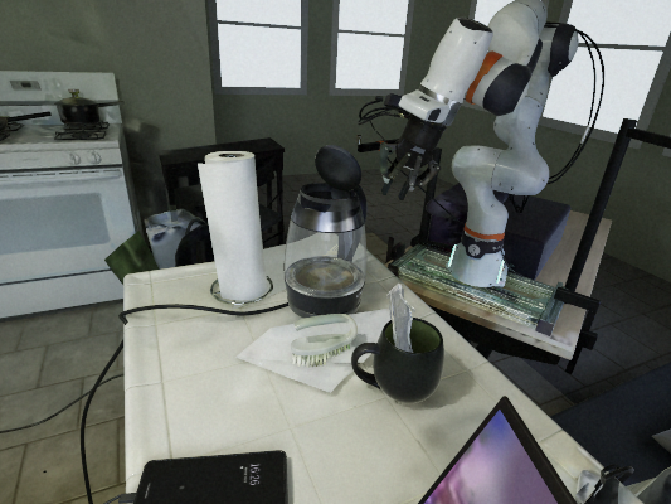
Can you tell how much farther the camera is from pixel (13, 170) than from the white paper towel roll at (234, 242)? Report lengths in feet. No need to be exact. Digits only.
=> 4
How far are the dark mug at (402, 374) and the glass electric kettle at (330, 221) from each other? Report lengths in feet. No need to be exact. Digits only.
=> 1
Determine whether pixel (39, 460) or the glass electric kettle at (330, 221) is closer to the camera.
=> glass electric kettle at (330, 221)
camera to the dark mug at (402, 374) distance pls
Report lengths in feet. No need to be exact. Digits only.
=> 2
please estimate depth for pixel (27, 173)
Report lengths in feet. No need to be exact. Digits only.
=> 7
